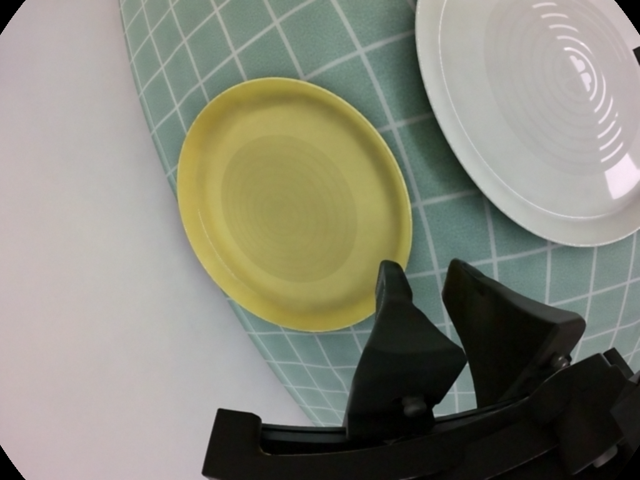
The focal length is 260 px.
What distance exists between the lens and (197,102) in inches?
6.81

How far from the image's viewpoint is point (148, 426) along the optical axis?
15.0 centimetres

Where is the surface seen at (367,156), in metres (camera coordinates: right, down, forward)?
(0.027, -0.047, 0.141)

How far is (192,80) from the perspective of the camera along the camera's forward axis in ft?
0.545

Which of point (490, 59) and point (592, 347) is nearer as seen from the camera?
point (490, 59)

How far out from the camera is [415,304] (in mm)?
174

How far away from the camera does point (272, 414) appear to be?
0.903ft

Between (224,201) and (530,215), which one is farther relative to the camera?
(224,201)

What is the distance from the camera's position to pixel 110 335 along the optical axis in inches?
5.92

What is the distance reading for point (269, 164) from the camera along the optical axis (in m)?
0.169

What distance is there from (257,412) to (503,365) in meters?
0.284

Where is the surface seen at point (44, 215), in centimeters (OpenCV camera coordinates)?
(-20.6, -1.8, 11.7)

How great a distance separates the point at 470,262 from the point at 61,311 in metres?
0.288

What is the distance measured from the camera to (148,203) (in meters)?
0.203

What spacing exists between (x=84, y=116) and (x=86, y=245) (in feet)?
0.382

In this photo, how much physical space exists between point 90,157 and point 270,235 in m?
0.176

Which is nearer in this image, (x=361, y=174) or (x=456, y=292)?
(x=456, y=292)

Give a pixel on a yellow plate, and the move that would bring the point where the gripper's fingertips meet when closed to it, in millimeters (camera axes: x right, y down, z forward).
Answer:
(269,179), offset (-82, -58, 54)
